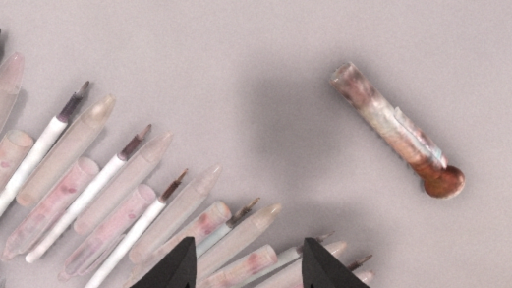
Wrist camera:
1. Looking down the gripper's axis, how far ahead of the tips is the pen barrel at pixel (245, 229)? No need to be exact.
About 4 centimeters.
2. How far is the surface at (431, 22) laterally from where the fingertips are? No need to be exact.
Right 7 centimeters.
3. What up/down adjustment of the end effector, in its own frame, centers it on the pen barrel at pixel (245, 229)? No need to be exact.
Down 3 centimeters.
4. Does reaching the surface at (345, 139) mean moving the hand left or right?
Right.
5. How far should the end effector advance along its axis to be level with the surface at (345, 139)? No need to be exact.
About 5 centimeters.
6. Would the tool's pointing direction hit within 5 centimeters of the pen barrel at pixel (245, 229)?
Yes.
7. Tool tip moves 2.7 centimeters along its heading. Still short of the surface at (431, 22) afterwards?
Yes.
